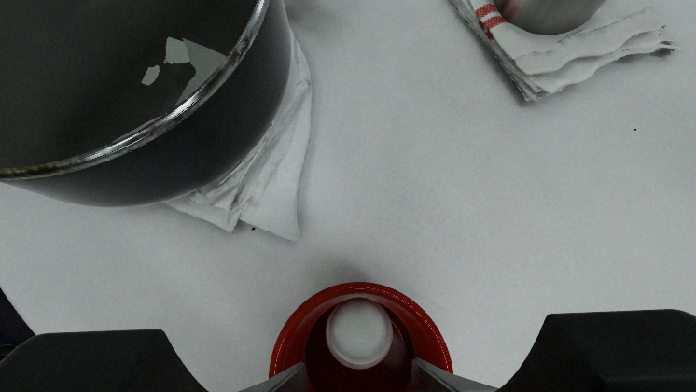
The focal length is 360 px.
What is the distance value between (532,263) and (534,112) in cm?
12.8

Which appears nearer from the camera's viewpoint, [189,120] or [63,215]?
[189,120]

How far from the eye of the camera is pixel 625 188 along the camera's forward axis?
0.284 m

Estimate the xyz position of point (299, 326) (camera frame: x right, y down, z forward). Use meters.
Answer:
(-0.026, 0.069, 0.189)

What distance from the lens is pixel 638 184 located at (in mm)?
285

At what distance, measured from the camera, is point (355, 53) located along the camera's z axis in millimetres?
325

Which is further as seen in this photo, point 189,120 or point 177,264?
point 177,264

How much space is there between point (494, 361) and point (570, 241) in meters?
0.108

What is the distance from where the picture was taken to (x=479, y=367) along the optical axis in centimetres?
25.0

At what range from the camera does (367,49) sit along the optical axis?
327mm

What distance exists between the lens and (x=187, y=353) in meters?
0.256

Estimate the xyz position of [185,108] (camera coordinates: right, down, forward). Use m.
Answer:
(-0.081, -0.043, 0.178)

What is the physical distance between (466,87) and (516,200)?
0.350 feet

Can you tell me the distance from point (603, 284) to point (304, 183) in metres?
0.237

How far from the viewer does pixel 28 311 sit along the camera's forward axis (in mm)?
266

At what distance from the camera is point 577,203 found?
282mm

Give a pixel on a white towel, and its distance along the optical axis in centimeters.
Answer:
[619, 38], 29.1 centimeters

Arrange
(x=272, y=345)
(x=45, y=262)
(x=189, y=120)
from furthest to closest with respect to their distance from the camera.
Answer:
(x=45, y=262) → (x=272, y=345) → (x=189, y=120)
